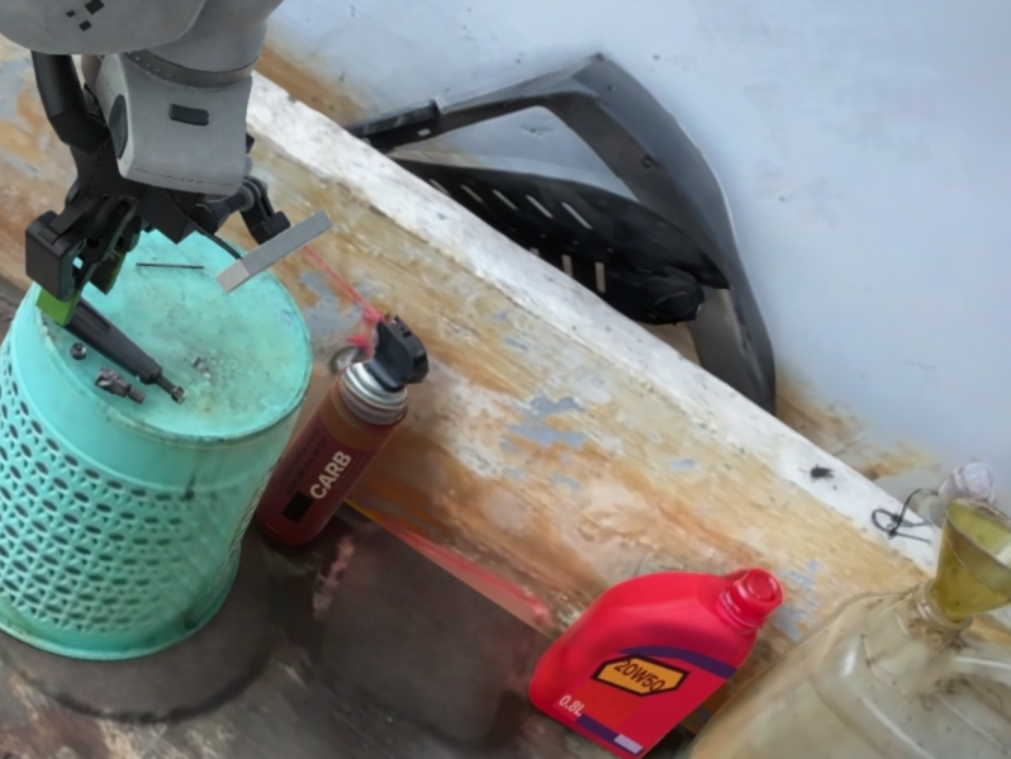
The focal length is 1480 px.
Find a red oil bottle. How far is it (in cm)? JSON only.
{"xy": [613, 650], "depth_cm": 116.7}
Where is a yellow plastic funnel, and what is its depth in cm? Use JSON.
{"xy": [967, 536], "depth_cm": 99.6}
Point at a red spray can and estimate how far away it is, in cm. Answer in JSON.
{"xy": [293, 498], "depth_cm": 119.0}
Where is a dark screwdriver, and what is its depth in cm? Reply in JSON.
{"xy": [100, 333], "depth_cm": 93.8}
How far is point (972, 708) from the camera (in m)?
1.05
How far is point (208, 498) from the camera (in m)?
0.99
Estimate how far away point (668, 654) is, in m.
1.14
